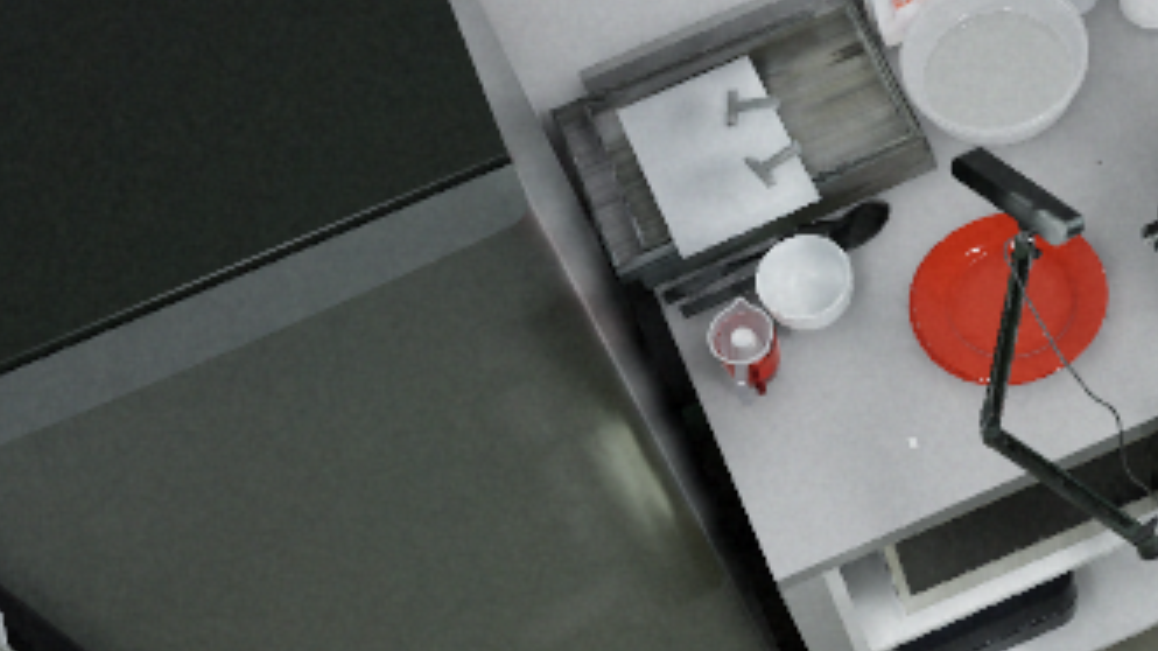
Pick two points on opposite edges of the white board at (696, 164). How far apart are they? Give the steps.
Real size ~ 20.2 cm
Edge pixels: (650, 185), (783, 126)
Apparent size = sqrt((783 - 650)**2 + (185 - 126)**2) = 145 px
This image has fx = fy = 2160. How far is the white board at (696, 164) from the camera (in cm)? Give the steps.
Depth = focal length * real size / apparent size = 2160 * 20.2 / 145 = 300.9 cm
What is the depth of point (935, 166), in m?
3.017
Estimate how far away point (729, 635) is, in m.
2.983
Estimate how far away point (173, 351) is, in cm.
203.2
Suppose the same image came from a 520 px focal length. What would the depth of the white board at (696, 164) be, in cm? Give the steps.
Depth = focal length * real size / apparent size = 520 * 20.2 / 145 = 72.4 cm
